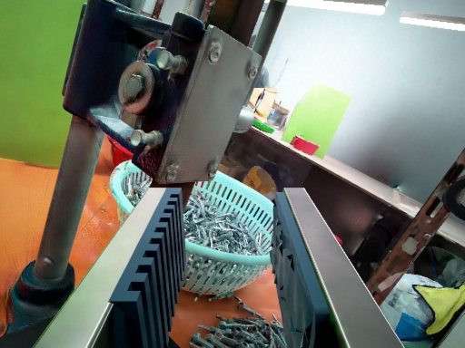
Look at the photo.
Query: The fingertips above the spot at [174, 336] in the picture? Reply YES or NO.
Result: YES
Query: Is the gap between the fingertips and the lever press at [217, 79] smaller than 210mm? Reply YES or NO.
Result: YES
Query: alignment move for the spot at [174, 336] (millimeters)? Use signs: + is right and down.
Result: -62, 243
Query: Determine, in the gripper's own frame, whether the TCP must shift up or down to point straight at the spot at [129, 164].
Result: down
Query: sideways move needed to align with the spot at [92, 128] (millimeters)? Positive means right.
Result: -112
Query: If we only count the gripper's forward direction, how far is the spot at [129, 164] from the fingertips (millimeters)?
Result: 381
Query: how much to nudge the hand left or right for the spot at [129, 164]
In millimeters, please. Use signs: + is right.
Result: -163
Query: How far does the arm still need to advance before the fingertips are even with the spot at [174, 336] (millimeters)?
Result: 172
